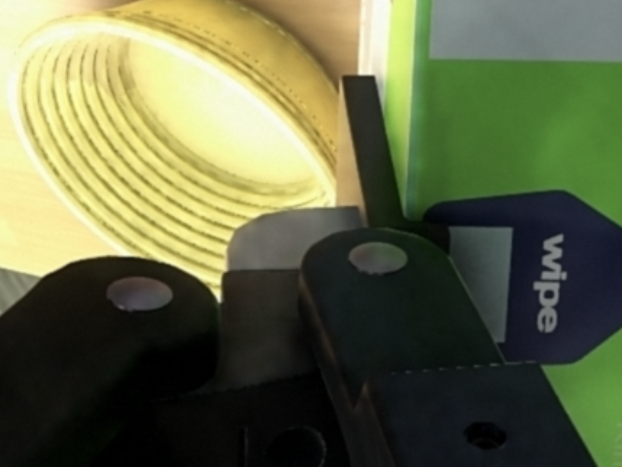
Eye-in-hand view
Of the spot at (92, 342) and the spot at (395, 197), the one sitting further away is the spot at (395, 197).
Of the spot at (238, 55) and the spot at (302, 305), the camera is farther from the spot at (238, 55).
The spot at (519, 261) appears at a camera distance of 14.0 cm.
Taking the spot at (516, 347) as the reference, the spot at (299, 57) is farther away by 69.8 cm.
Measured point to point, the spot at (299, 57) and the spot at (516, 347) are 70.5 cm apart.
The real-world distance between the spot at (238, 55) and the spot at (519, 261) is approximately 67.2 cm.
